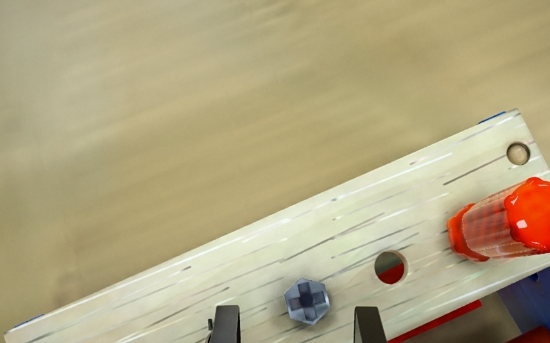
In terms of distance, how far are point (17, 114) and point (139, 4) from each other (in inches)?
4.20

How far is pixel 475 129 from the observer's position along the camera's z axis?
29.9cm

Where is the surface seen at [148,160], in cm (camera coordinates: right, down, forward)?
(-8.0, -0.7, 41.8)

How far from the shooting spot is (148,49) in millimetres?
431

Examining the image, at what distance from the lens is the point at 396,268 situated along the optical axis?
0.397 m

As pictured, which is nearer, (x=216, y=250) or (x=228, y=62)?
(x=216, y=250)

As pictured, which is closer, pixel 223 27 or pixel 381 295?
pixel 381 295

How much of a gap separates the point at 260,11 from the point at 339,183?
12.6 centimetres

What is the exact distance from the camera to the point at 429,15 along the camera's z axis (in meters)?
0.436

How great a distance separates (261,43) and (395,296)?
0.689 feet

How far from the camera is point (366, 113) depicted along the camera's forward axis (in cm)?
42.4

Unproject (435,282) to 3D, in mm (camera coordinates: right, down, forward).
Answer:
(70, 48, 287)

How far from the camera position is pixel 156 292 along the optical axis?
0.286m

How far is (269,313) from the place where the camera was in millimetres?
285

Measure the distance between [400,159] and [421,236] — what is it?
3.5 cm

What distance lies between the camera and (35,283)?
40.5 cm
